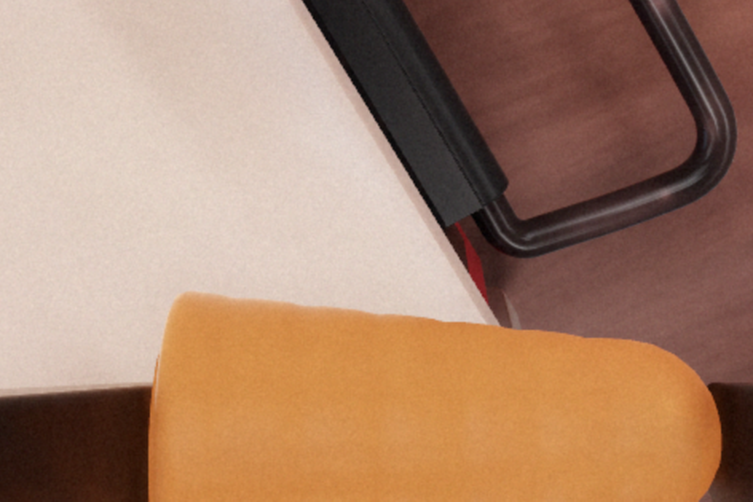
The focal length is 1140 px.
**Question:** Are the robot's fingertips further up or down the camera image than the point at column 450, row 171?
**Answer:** Down

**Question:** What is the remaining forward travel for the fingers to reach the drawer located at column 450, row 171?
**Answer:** Approx. 101 mm

